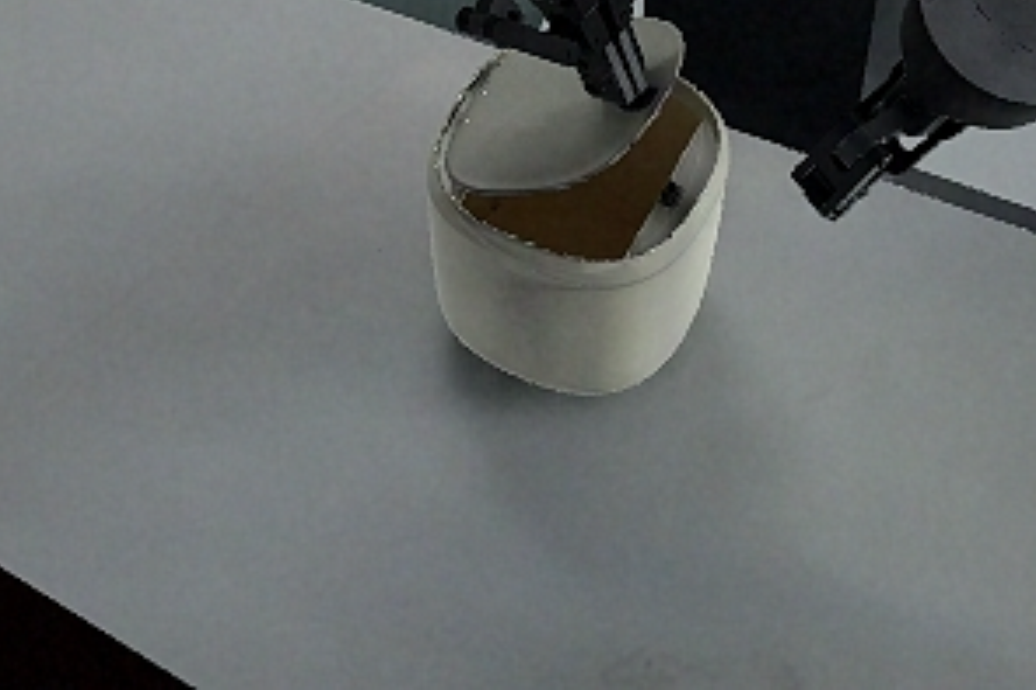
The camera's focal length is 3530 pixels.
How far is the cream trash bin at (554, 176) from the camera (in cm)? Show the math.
Physical size ≈ 13.8 cm
Opposite edges: (430, 206), (721, 206)
Size in the image = 721 − 430 = 291 px
Distance = focal length × physical size / size in the image = 3530 × 13.8 / 291 = 167.4 cm
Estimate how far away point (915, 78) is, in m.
1.443
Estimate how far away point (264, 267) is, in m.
1.813
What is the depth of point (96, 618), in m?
1.700
